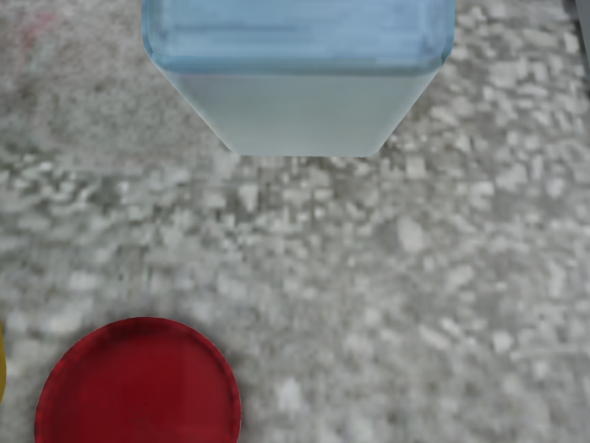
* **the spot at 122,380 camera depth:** 0.304m
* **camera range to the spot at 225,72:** 0.085m
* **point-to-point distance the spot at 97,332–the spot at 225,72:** 0.248m
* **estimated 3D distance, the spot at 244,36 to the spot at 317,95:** 0.018m
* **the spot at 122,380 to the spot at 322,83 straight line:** 0.244m
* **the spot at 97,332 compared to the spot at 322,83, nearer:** the spot at 322,83
